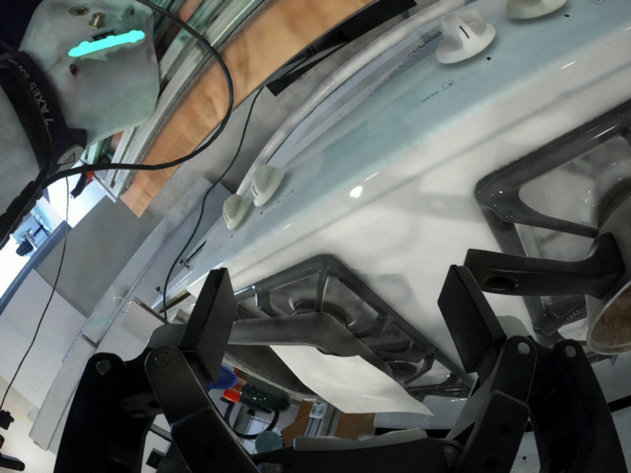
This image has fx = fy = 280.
Could you tell me how far apart the surface at (238, 166) and the burner grate near (297, 273) really are, in centimeters? Return JSON. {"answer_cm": 127.3}
Say whether the burner grate near (297, 273) sits closer to the lens than the stove knob near (233, 214) does. Return JSON. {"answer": true}
what depth is the white sheet near (315, 369) at
I need it in centimeters. Return JSON. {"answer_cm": 30.9}
Tell me the distance from the viewpoint to the surface at (336, 298). I need it in centimeters. Return JSON. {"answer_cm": 37.3}
